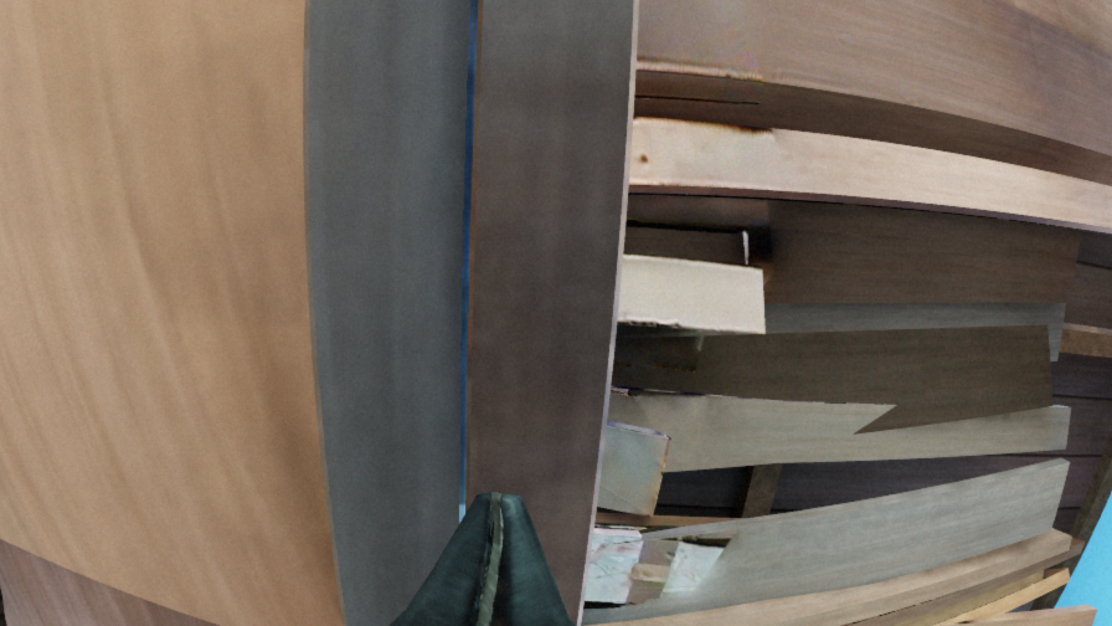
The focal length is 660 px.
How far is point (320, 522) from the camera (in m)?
0.243
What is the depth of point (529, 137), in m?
0.117
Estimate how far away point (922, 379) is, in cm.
115.1
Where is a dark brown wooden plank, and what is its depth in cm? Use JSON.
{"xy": [550, 291], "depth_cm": 12.7}
